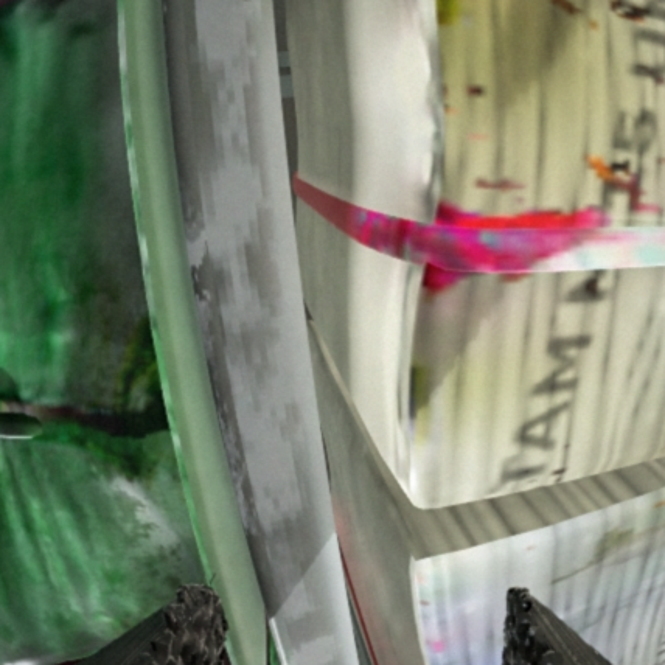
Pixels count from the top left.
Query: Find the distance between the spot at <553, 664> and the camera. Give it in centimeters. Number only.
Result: 6.1
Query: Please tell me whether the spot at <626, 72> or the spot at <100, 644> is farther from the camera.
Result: spot at <100, 644>
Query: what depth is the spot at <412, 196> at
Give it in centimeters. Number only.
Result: 14.4
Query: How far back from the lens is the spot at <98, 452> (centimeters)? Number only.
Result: 14.1
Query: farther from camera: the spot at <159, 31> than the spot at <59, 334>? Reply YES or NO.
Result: NO
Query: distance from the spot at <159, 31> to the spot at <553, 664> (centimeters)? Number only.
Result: 14.2
